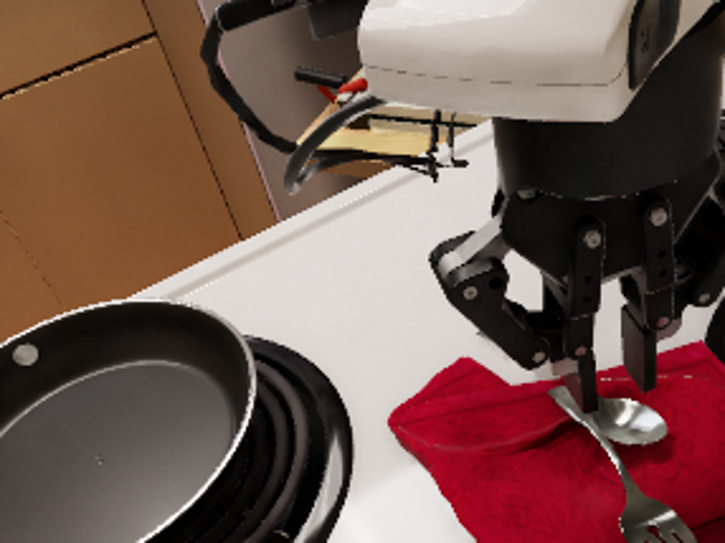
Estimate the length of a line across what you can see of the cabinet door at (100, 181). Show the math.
Physical span ≈ 38.5 cm
Opposite edges: (7, 220), (199, 141)
Apparent span = √((199 − 7)² + (220 − 141)²) = 208 px
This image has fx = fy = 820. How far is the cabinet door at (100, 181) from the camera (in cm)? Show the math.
Distance = focal length × physical span ÷ apparent span = 820 × 38.5 ÷ 208 = 151.8 cm
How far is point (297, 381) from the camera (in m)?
0.51
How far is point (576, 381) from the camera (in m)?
0.35
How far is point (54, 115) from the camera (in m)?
1.45
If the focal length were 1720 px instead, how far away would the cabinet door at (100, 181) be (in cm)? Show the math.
Distance = focal length × physical span ÷ apparent span = 1720 × 38.5 ÷ 208 = 318.4 cm
